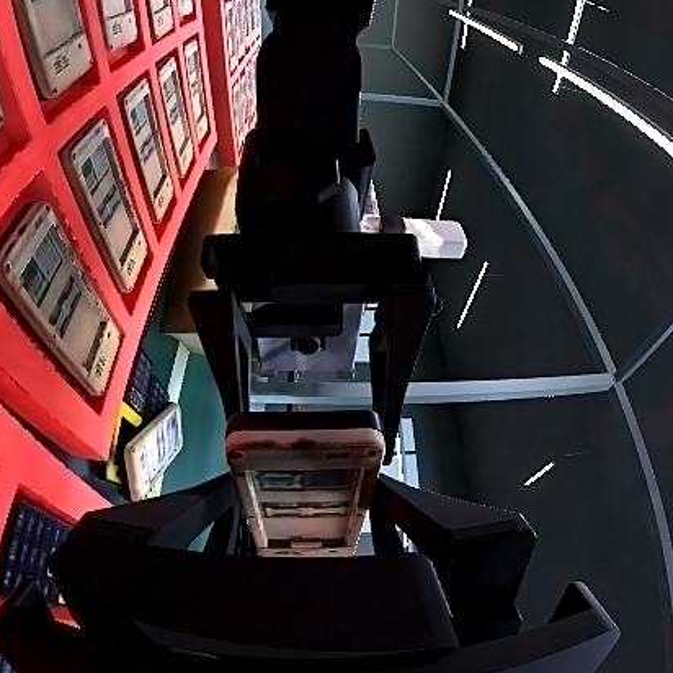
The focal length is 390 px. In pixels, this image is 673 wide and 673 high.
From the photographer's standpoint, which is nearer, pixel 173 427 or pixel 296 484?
pixel 296 484

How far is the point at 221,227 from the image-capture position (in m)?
0.391

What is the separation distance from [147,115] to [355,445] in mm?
281

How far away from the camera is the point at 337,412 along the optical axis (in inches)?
4.60

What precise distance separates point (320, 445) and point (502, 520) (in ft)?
0.181

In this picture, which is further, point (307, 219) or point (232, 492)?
point (307, 219)

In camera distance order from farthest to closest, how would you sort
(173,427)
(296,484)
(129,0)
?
(173,427) > (129,0) > (296,484)

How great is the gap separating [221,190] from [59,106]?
0.903 ft

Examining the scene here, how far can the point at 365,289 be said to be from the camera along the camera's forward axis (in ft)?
0.555

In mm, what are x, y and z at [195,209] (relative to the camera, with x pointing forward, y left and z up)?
(407, 159, 142)

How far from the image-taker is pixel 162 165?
0.282m

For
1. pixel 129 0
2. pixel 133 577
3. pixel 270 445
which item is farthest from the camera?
pixel 129 0

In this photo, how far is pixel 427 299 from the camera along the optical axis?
0.165 metres

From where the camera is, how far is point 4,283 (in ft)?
0.388

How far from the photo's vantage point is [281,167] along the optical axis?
0.184m

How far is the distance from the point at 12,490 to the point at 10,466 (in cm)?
1.1

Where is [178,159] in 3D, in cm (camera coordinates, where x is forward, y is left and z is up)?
(31.3, 14.3, 16.1)

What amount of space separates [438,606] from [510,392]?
100.5cm

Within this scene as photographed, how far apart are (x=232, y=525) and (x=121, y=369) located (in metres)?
0.157

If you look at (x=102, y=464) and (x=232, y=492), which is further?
(x=102, y=464)

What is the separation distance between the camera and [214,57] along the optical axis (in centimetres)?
42.5

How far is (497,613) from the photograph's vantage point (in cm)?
6.6

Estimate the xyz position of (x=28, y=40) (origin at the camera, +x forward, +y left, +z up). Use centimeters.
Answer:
(9.7, 13.3, 12.8)
